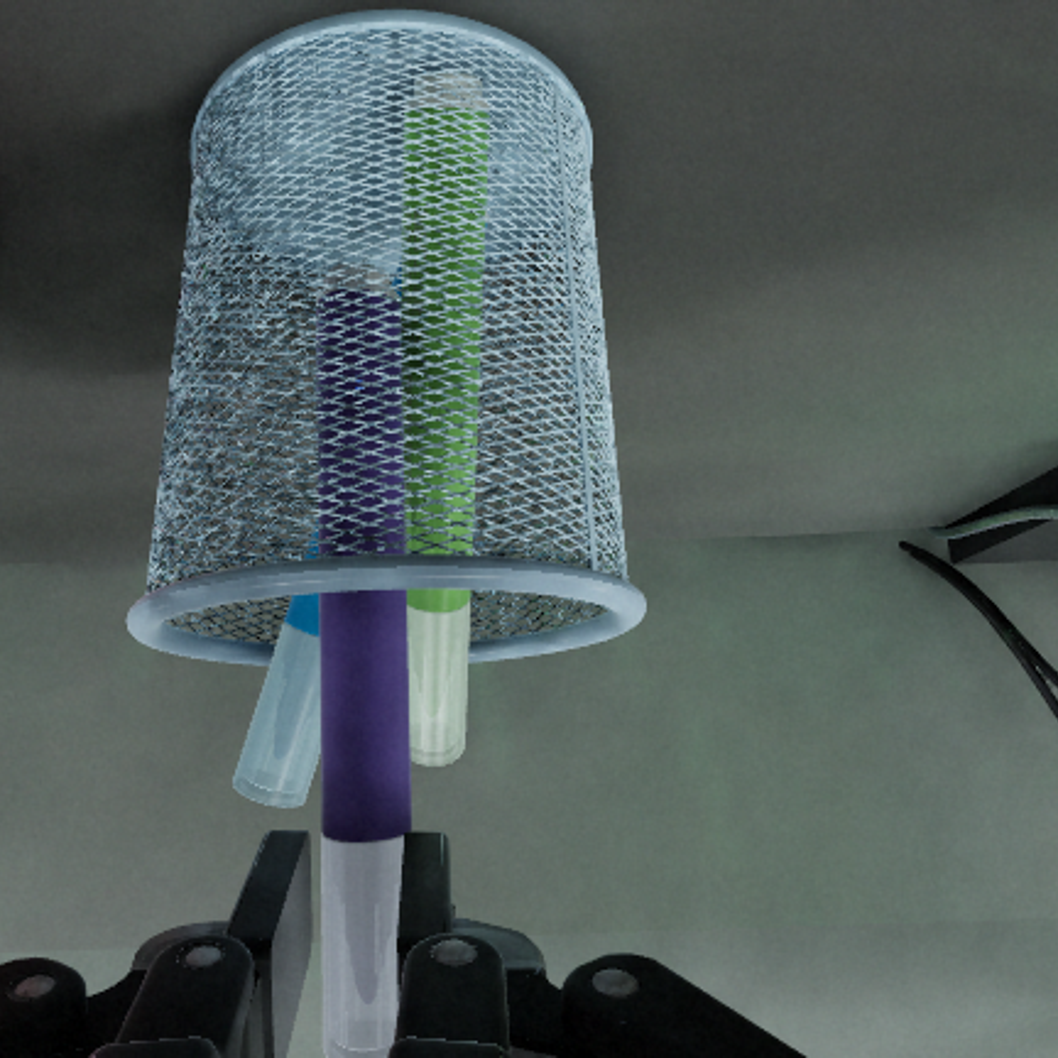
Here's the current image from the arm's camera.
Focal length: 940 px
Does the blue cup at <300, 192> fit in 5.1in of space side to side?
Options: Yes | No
Yes
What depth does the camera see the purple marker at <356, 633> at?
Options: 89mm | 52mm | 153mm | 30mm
153mm
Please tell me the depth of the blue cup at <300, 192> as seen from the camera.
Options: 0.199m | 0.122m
0.199m
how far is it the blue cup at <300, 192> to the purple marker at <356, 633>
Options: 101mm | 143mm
101mm
